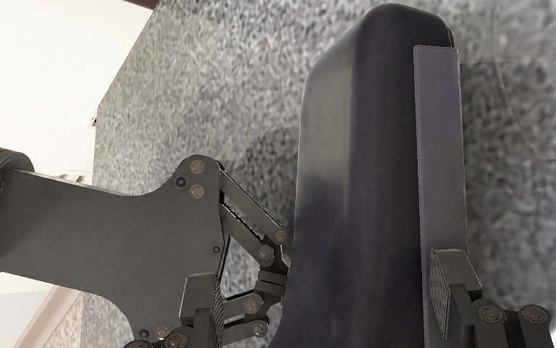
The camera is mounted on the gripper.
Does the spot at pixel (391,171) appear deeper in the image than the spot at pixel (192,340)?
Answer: yes
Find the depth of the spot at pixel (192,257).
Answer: 10.0 inches
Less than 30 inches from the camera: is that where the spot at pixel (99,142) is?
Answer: yes
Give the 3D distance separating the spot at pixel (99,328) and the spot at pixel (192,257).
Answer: 7.0 inches
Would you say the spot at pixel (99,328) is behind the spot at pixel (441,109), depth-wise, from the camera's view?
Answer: yes
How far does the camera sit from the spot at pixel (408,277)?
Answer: 7.1 inches
